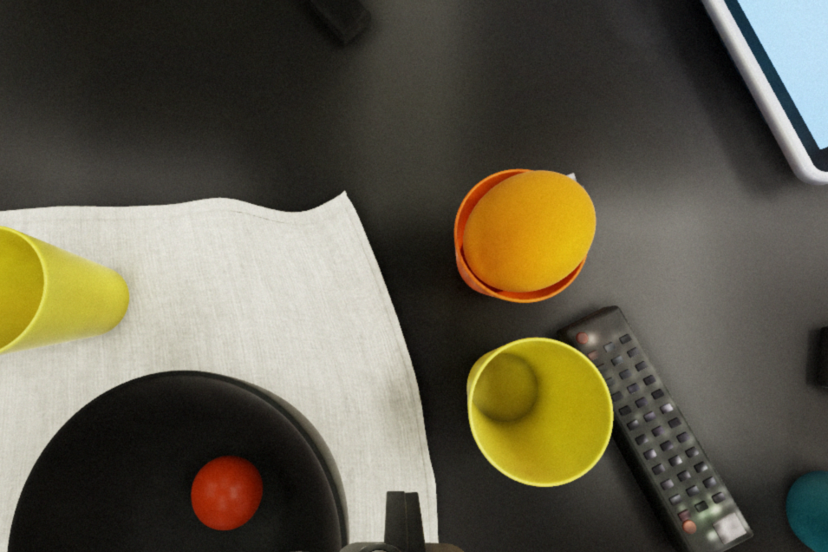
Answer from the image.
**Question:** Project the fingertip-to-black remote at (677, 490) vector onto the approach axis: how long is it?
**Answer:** 130 mm along the approach axis.

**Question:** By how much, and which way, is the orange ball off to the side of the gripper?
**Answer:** 69 mm right, more or less.

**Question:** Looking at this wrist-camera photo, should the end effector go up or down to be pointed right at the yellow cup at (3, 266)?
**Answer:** Up.

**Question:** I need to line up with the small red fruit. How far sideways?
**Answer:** Just about 100 mm left.

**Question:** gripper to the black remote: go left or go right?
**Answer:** Right, judging by the image.

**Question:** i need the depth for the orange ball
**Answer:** Estimated at 185 mm.

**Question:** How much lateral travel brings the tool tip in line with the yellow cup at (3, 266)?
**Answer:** From here, 264 mm left.

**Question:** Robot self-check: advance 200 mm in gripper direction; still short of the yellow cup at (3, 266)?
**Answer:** no

